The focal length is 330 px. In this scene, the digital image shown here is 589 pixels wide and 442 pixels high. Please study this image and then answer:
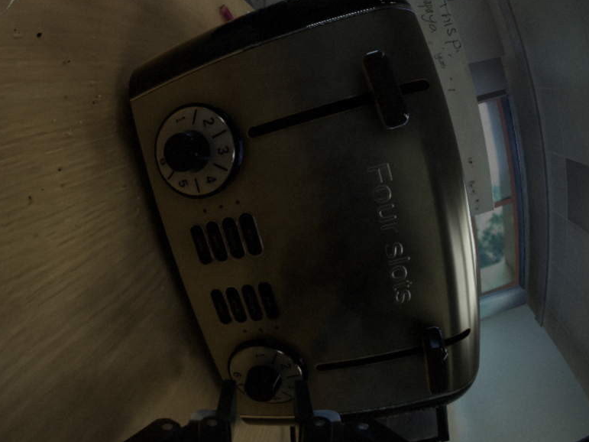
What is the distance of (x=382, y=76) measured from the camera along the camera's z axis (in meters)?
0.116

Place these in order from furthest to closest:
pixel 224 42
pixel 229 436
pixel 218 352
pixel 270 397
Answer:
pixel 218 352 → pixel 270 397 → pixel 224 42 → pixel 229 436

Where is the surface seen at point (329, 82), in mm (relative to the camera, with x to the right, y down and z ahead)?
(18, -65, 148)

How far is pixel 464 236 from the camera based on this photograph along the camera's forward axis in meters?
0.162

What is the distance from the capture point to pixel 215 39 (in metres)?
0.155

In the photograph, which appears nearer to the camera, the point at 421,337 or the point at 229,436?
the point at 229,436

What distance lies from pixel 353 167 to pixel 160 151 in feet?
0.333

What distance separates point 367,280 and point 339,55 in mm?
113

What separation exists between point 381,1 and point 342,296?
15.4 cm

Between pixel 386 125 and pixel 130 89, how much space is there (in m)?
0.147

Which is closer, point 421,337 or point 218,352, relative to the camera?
point 421,337

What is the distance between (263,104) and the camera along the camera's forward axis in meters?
0.156

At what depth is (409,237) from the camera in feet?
0.526

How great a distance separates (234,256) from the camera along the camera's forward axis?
17.7cm

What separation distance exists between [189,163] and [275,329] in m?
0.104

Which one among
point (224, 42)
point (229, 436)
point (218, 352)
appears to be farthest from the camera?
point (218, 352)

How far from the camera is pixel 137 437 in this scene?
0.103 m

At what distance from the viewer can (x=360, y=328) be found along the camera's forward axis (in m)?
0.176

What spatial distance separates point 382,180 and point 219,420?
0.133 meters

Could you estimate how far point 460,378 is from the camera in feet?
0.583

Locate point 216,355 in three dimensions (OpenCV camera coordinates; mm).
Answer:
(-49, 88, 201)

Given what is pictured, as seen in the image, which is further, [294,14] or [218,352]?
[218,352]

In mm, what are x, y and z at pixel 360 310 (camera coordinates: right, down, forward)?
(36, 48, 173)
